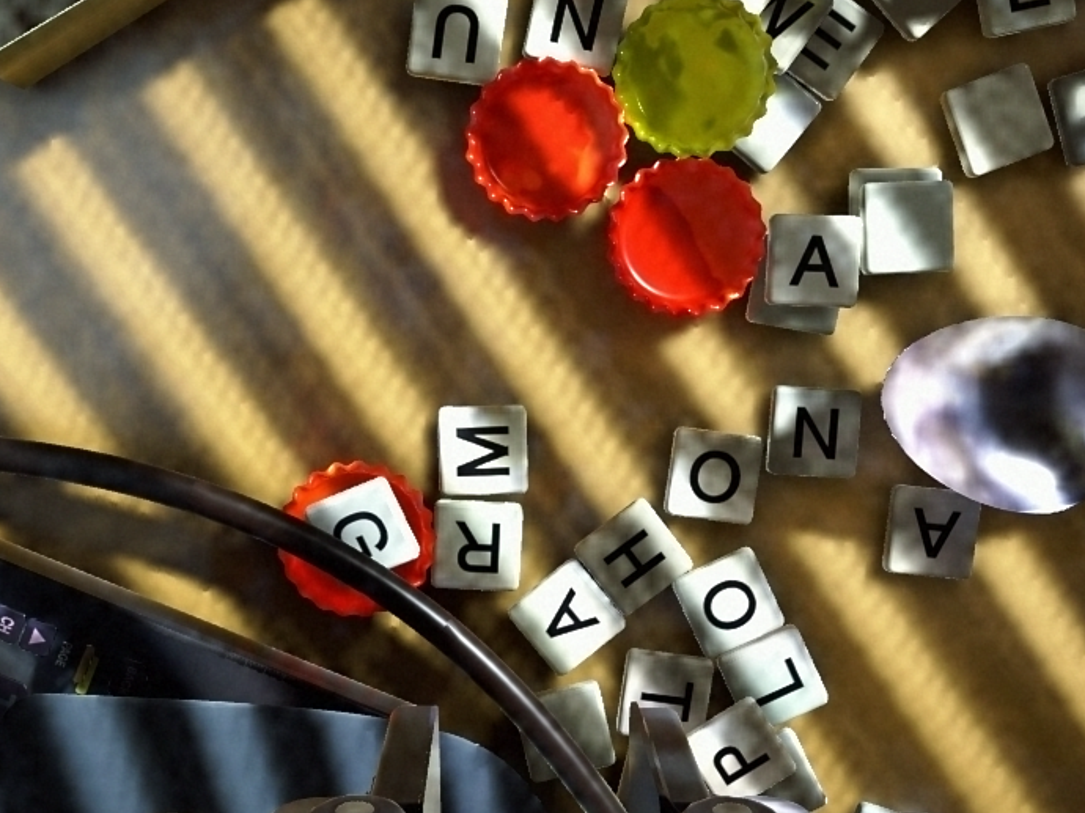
Operator: Give your best guess for how wide the letter tile at (559, 623) is. Tell me briefly.
Robot: Close to 1.9 cm.
Operator: How wide is the small red crown cap at (554, 172), so I know how far to open the claw? Tell me briefly.
Robot: 3.2 cm
Operator: Could you tell me the width of the blank letter tile at (1002, 110)? Tell me briefly.
Robot: It's about 1.9 cm across.
